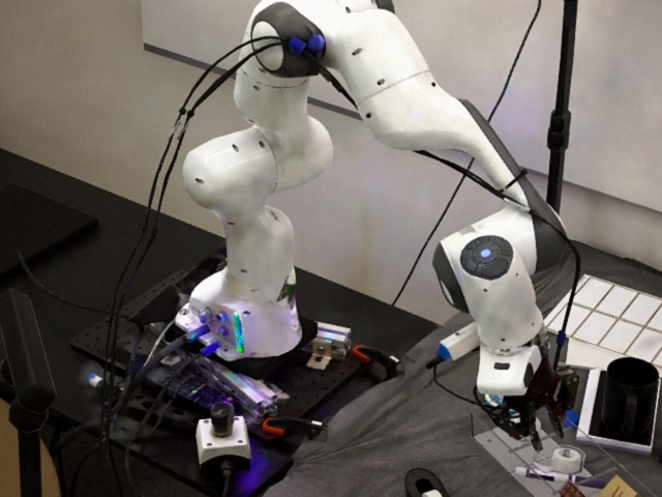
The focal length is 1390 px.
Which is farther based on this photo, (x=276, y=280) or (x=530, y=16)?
(x=530, y=16)

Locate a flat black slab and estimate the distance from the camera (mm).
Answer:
(44, 222), 2796 mm

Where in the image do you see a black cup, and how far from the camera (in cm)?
[620,411], 222.2 cm

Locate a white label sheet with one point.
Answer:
(659, 322)

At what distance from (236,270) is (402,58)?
57.5 cm

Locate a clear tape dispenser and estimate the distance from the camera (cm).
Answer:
[573, 458], 217.9 cm

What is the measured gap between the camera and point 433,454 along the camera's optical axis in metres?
2.23

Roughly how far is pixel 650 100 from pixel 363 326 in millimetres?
677

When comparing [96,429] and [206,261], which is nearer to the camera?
[96,429]

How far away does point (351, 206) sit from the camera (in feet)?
10.32

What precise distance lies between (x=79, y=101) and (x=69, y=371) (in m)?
1.32

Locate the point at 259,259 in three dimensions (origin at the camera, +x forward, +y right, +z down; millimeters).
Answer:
(2232, -115, 17)

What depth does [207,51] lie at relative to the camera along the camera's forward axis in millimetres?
3214

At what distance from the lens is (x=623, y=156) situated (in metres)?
2.66

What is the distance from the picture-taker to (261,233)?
7.227 feet

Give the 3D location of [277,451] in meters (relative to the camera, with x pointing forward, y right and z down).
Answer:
(2.231, -0.085, 0.326)

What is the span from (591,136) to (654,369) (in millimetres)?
606

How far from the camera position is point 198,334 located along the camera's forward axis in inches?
92.44

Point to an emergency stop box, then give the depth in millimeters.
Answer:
(228, 433), 2170 millimeters

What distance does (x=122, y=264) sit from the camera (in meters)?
2.71

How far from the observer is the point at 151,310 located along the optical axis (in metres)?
2.38

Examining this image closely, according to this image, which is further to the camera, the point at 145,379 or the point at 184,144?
the point at 184,144
